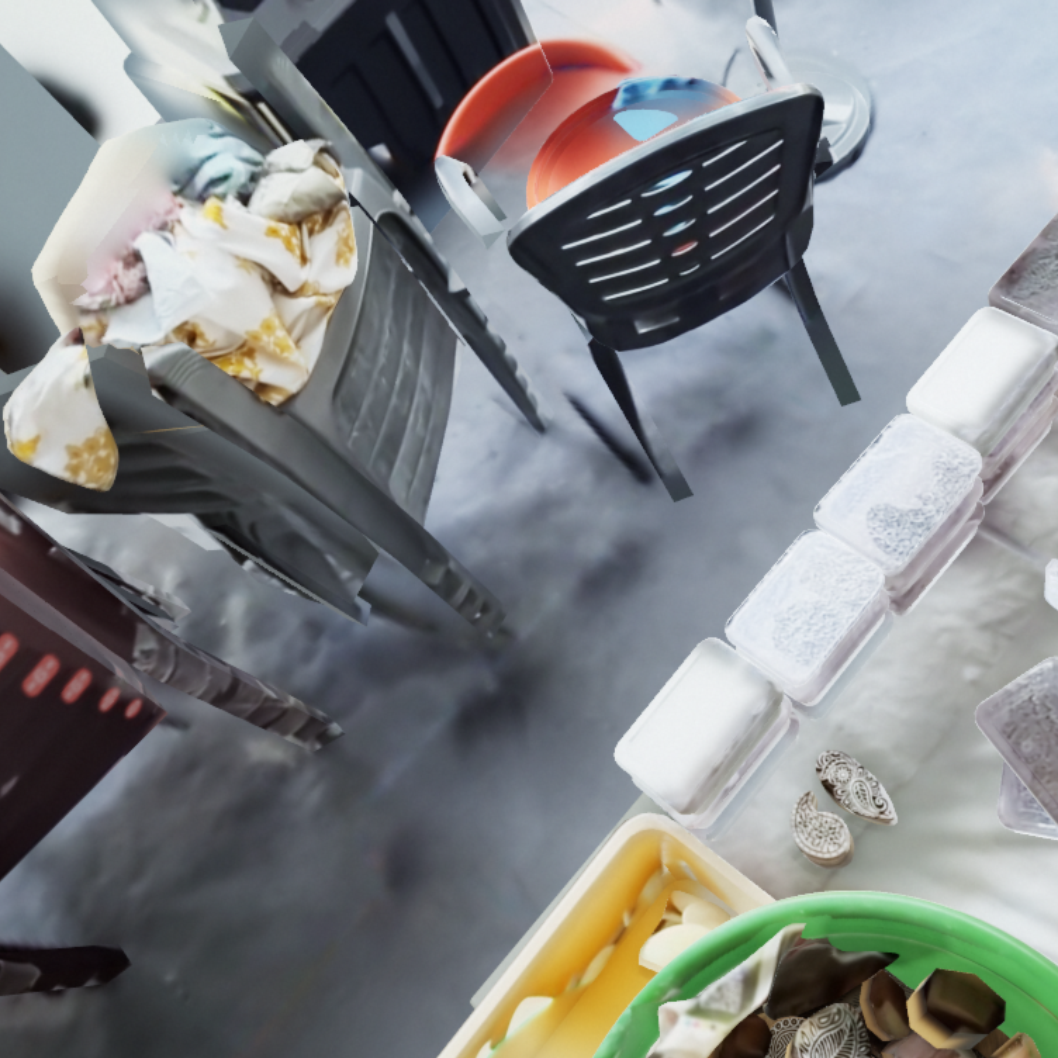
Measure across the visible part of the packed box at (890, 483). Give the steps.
True size ~ 9.6 cm
Edge pixels: (859, 457), (941, 526)
Apparent size = sqrt((941 - 859)**2 + (526 - 457)**2) = 107 px
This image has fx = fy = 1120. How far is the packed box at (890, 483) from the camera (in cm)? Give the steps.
Depth = focal length * true size / apparent size = 1120 * 9.6 / 107 = 100.5 cm
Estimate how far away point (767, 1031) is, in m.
0.750
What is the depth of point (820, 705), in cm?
102.3
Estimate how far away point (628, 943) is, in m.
1.009
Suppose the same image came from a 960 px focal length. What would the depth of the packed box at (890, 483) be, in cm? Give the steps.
Depth = focal length * true size / apparent size = 960 * 9.6 / 107 = 86.1 cm
